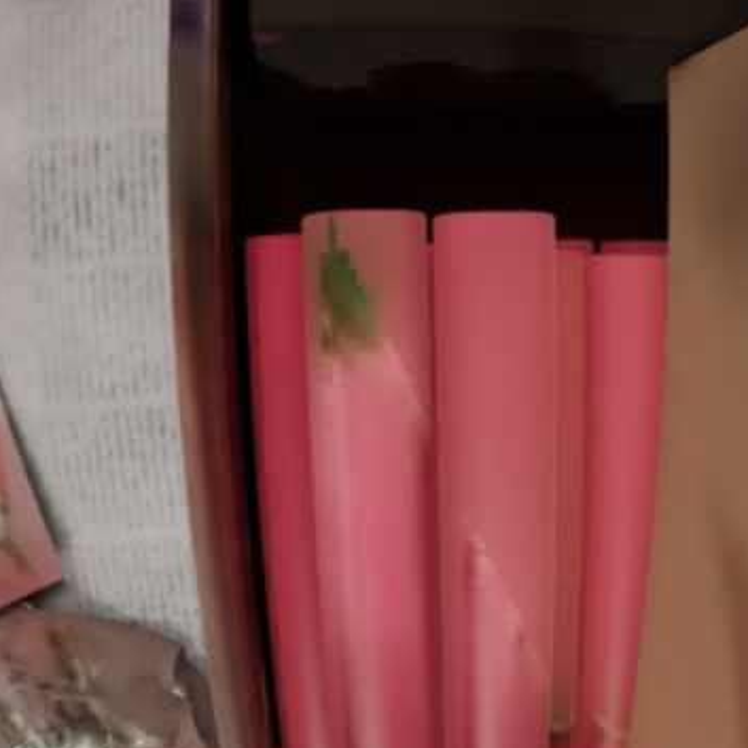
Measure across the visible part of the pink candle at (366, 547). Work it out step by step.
True size ≈ 3.4 cm
Endpoints: (317, 549), (434, 545)
Size in the image = sqrt((434 - 317)^2 + (549 - 545)^2) = 117 px
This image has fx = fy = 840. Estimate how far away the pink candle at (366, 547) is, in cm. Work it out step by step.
Distance = focal length * true size / size in the image = 840 * 3.4 / 117 = 24.4 cm
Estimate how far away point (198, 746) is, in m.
0.336
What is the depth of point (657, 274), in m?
0.257
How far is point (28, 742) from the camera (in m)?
0.317
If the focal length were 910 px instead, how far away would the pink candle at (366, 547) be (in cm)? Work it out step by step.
Distance = focal length * true size / size in the image = 910 * 3.4 / 117 = 26.4 cm
